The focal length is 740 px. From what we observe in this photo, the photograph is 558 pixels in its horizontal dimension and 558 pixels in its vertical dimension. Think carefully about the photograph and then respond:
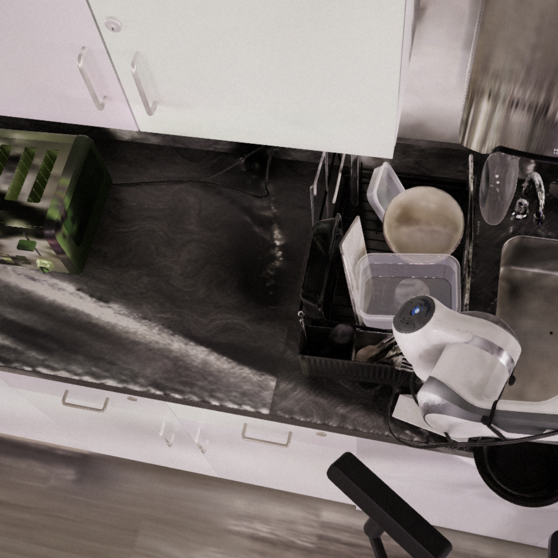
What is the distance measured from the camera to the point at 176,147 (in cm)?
174.4

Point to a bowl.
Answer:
[410,227]

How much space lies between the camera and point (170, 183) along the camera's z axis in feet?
5.561

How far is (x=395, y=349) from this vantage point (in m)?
1.271

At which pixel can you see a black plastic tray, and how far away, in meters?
(319, 279), 1.276 meters

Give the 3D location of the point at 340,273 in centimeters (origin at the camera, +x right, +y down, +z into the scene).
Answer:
(12.6, -1.2, 153.1)

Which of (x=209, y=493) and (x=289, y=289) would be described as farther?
(x=209, y=493)

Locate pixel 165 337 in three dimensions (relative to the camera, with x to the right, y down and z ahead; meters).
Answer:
(-0.232, 0.119, 1.519)

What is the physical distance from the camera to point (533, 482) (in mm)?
1323

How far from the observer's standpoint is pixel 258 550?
213.2 cm

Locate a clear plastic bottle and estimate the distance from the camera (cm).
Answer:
(500, 195), 146.5 cm

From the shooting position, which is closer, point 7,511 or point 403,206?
point 403,206

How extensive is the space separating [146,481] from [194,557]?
0.271 meters

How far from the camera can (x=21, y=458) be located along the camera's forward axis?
2.320 meters

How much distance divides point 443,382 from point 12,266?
1.029 meters

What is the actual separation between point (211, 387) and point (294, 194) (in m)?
0.476

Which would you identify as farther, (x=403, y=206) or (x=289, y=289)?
(x=289, y=289)

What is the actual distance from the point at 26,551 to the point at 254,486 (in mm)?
702

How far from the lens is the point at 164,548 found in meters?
2.156

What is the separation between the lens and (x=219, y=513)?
2188 millimetres
